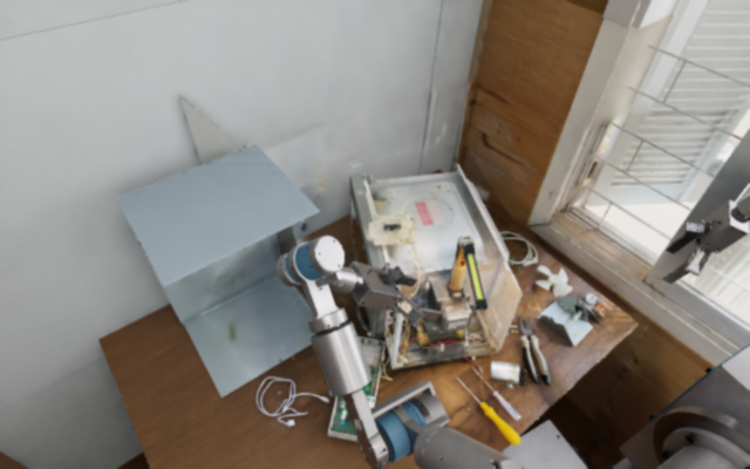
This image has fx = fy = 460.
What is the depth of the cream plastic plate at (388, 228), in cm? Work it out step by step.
Real size ≈ 11.8 cm
Edge pixels: (367, 228), (414, 228)
Size in pixels = 414 - 367 = 47 px
Distance from the camera = focal length · real size / size in pixels = 460 · 11.8 / 47 = 115.5 cm
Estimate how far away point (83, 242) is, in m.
1.089
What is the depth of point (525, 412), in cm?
117.5
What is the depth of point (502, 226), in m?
1.631
